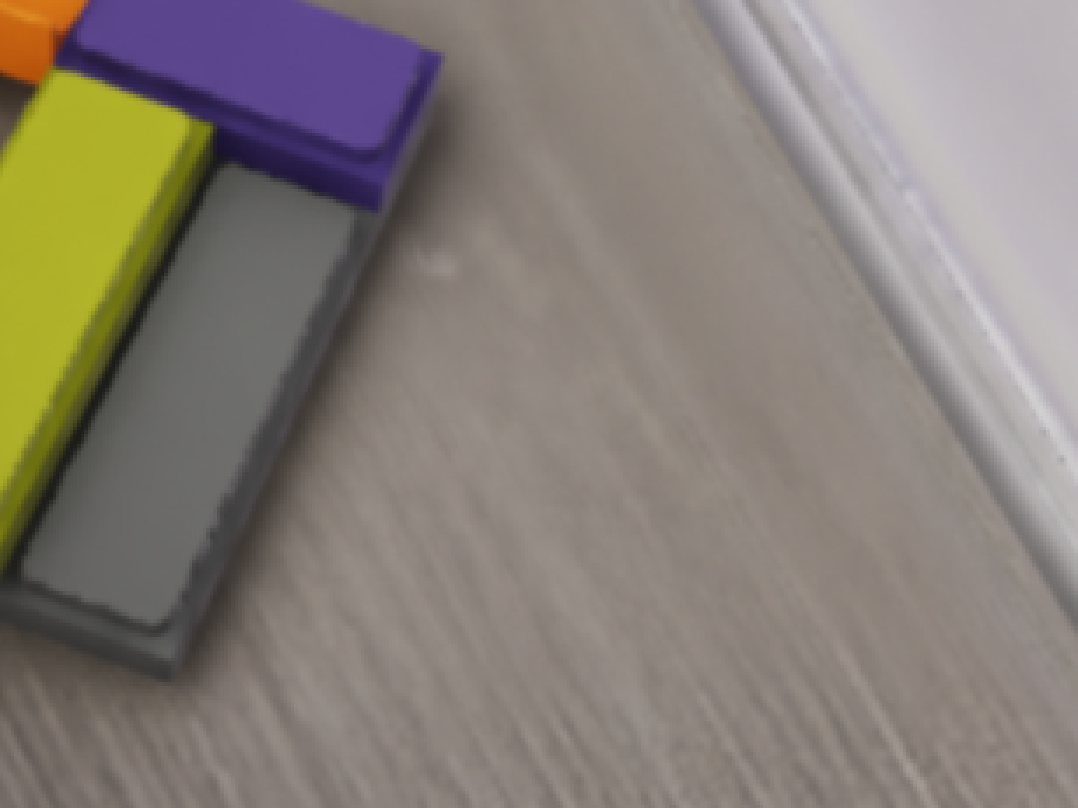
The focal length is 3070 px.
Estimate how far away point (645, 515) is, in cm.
54.2
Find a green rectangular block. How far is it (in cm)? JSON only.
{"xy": [22, 341], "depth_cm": 51.4}
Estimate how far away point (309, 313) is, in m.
0.537
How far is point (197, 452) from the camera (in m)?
0.519
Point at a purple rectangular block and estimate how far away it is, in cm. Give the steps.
Location: (264, 75)
Edges: (81, 13), (415, 134)
Apparent size = sqrt((415 - 81)**2 + (134 - 13)**2) = 355 px
Actual size ~ 6.4 cm
Distance = focal length * actual size / apparent size = 3070 * 6.4 / 355 = 55.3 cm
